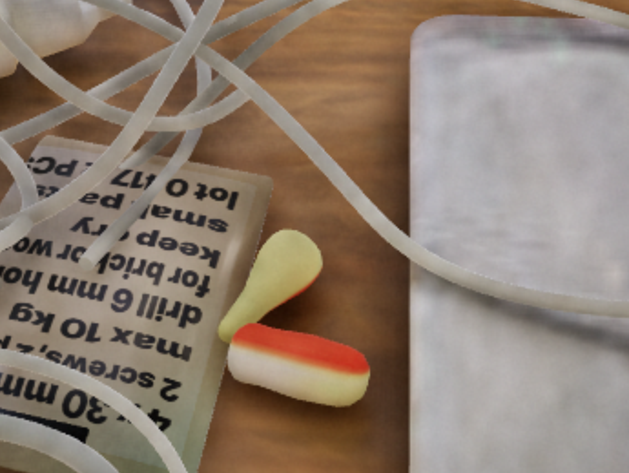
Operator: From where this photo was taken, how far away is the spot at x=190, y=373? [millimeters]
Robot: 243 mm
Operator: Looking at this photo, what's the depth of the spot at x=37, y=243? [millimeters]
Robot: 264 mm
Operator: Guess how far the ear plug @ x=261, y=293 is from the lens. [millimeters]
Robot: 251 mm
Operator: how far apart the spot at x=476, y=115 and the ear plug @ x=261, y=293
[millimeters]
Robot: 60 mm
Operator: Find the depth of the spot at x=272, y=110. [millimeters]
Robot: 270 mm
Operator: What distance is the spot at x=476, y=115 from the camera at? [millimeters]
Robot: 277 mm
